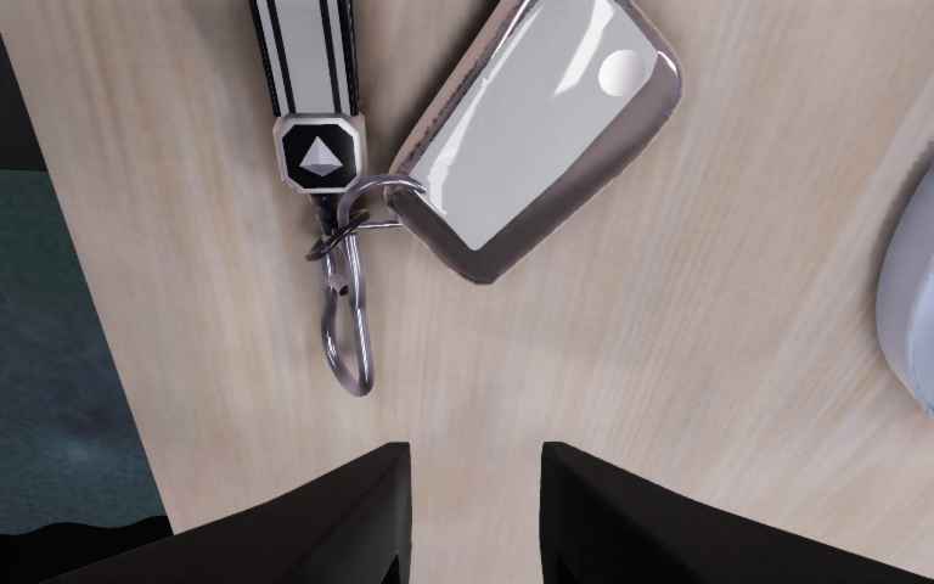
To aim the arm at the spot at pixel x=353, y=35, jog it 0.023 metres left and 0.061 metres up.
Expressed in the hand's own frame, the displacement to the key fob keychain at x=493, y=186 is 0.004 metres right, 0.032 metres up and 0.059 metres forward.
To line the gripper up with the spot at pixel x=881, y=344, it needs to move 0.122 metres right.
The spot at pixel x=414, y=157 has a depth from the camera of 0.127 metres.
The tool-frame vertical offset from the gripper line to the spot at pixel x=414, y=157 comes out to 0.038 metres up.
